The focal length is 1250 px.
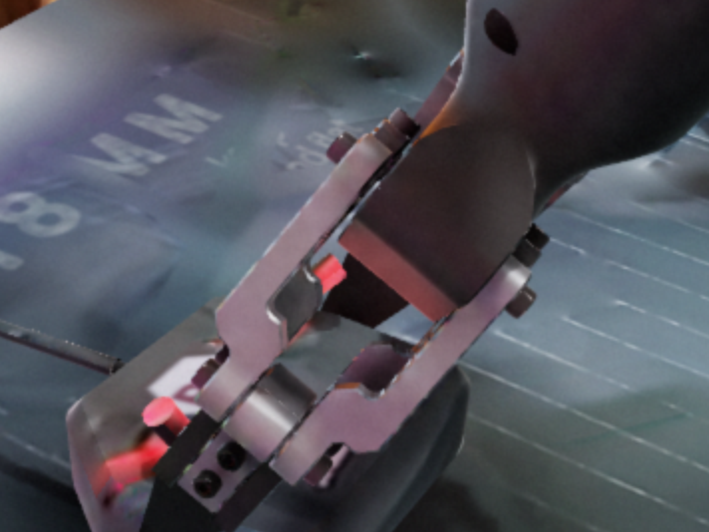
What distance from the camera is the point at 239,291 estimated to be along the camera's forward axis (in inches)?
8.37

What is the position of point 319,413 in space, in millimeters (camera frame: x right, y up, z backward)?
(-6, -25, -213)

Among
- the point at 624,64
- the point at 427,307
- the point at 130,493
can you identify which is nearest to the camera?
the point at 624,64

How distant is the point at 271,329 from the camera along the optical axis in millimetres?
213

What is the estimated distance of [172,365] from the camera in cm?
30.5

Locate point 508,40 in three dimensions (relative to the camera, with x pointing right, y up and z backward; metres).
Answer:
(0.026, 0.038, -0.212)

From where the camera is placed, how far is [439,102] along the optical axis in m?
0.279

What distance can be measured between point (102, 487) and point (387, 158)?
113 mm

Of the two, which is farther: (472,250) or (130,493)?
(130,493)

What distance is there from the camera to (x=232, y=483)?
9.34 inches

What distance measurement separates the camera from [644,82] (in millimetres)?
202

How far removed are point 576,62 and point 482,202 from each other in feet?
0.089

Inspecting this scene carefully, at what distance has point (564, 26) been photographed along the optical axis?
0.659 ft

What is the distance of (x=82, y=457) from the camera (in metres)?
0.285

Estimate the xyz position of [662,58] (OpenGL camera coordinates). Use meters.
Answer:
(0.049, 0.033, -0.199)

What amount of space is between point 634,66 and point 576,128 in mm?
15

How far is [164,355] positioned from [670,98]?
5.94 inches

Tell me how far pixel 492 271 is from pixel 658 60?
0.043 metres

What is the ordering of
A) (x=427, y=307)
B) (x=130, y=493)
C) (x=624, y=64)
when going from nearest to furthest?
(x=624, y=64), (x=427, y=307), (x=130, y=493)

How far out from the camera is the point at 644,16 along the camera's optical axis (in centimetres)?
19.5

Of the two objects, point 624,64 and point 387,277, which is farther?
point 387,277

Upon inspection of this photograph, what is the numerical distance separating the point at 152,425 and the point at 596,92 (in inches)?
4.80

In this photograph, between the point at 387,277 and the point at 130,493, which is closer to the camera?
the point at 387,277
